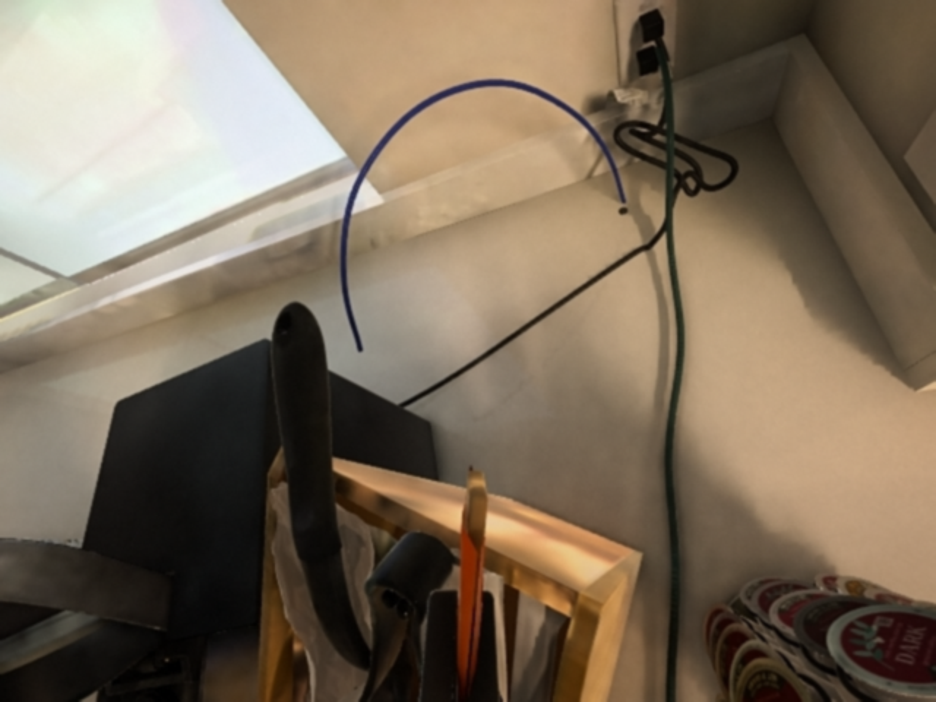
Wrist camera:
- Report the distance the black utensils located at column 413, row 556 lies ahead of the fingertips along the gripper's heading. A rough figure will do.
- Measured along the approach axis, the fingertips are short of the black utensils located at column 413, row 556 by 4 centimeters.
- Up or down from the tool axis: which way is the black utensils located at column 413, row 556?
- To aim directly at the black utensils located at column 413, row 556, the end effector must shift, in its own frame, down.
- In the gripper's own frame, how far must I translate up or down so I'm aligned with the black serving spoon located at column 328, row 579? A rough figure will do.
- For the arm to point straight at the black serving spoon located at column 328, row 579, its up/down shift in the gripper frame is 7 centimeters down.
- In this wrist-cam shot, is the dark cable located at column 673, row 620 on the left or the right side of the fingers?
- To line up with the dark cable located at column 673, row 620, the gripper must shift right.
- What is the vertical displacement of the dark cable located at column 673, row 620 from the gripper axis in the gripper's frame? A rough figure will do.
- To line the gripper up with the dark cable located at column 673, row 620 in its own frame, it must move 34 centimeters down.
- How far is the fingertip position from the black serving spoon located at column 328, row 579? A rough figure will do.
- Distance from the fingertips to the black serving spoon located at column 328, row 579: 11 centimeters.
